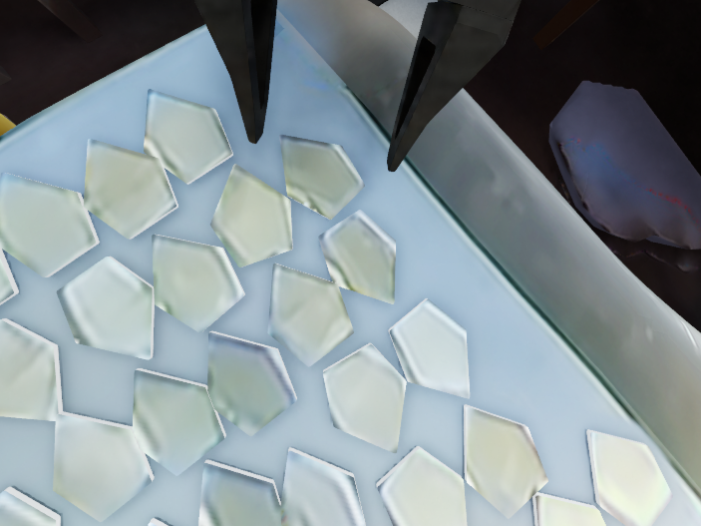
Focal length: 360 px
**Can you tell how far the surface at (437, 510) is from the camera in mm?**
206 mm

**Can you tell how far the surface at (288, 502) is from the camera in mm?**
212 mm

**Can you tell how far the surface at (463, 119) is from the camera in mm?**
227 mm

